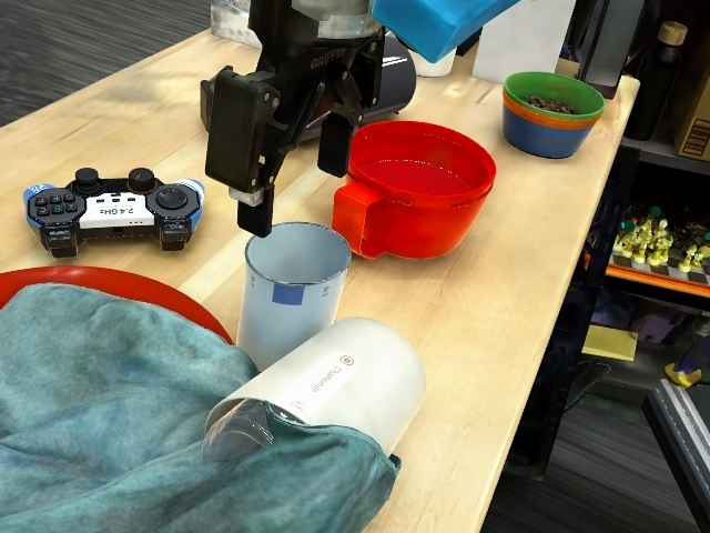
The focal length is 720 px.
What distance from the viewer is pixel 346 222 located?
609 millimetres

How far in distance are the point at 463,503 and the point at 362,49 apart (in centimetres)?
29.3

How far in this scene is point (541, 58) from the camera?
0.975 metres

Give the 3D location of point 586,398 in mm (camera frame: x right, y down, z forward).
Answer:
(602, 342, 1882)

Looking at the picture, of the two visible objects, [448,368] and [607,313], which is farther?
[607,313]

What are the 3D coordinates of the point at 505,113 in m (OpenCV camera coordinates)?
(0.178, -0.181, 0.858)

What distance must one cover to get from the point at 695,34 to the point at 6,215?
1465 mm

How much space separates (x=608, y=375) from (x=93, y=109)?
58.54 inches

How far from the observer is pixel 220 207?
688mm

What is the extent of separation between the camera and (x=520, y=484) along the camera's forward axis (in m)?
1.693

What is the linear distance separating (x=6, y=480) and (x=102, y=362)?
0.105 metres

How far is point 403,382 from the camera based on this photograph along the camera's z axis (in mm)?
439

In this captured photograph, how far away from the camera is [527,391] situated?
54.9 cm

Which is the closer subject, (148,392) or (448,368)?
(148,392)

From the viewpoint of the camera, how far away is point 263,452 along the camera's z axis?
362 mm

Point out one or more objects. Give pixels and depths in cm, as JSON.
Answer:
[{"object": "red container", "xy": [405, 187], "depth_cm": 68.2}, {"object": "blue bowl", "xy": [545, 144], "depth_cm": 83.6}, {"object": "green bowl", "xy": [585, 98], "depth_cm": 88.2}, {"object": "black flask", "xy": [663, 56], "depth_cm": 140.7}]

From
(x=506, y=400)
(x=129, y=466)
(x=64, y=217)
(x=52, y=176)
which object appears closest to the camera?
(x=129, y=466)

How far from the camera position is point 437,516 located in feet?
1.482
